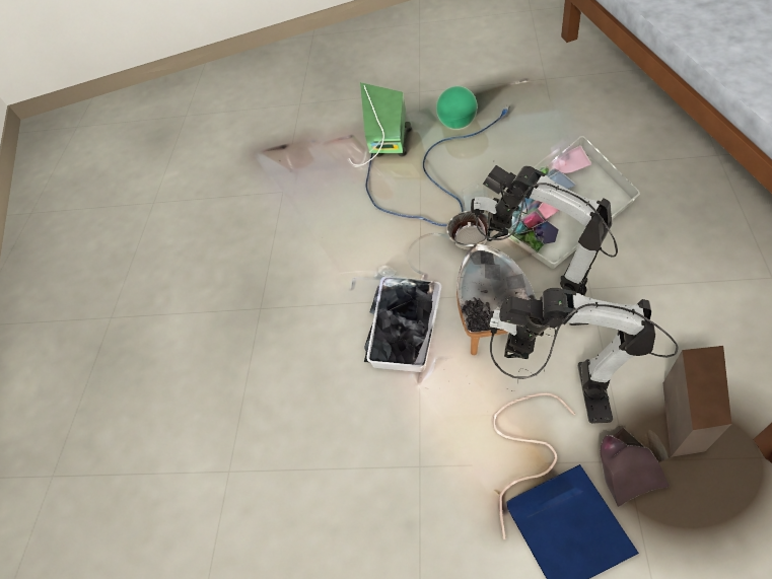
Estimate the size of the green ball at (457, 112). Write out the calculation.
Actual size ≈ 17.6 cm
Edge pixels: (457, 86), (457, 128)
Size in the image = 128 - 86 = 42 px
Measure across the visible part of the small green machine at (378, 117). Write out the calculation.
Actual size ≈ 19.8 cm
Edge pixels: (363, 119), (405, 115)
Size in the image = √((405 - 363)² + (119 - 115)²) = 42 px
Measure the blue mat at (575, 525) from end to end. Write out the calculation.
Actual size ≈ 24.7 cm
Edge pixels: (530, 550), (608, 507)
Size in the image = √((608 - 530)² + (550 - 507)²) = 89 px
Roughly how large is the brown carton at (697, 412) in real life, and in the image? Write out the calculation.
Actual size ≈ 29.8 cm
Edge pixels: (691, 348), (702, 452)
Size in the image = √((702 - 691)² + (452 - 348)²) = 105 px
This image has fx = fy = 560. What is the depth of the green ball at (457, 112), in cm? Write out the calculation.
Distance from the camera = focal length · actual size / size in the image = 560 · 17.6 / 42 = 234.7 cm
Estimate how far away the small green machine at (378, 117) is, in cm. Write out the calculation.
Distance from the camera = focal length · actual size / size in the image = 560 · 19.8 / 42 = 264.0 cm
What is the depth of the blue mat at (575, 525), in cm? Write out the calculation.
Distance from the camera = focal length · actual size / size in the image = 560 · 24.7 / 89 = 155.4 cm
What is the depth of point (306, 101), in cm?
277.2
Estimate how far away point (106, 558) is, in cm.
163.6
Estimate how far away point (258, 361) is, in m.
1.95
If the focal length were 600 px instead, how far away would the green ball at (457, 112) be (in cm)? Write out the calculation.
Distance from the camera = focal length · actual size / size in the image = 600 · 17.6 / 42 = 251.4 cm
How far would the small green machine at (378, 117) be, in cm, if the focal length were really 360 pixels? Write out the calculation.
Distance from the camera = focal length · actual size / size in the image = 360 · 19.8 / 42 = 169.7 cm
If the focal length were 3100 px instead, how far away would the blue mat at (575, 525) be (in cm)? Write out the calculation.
Distance from the camera = focal length · actual size / size in the image = 3100 · 24.7 / 89 = 860.3 cm
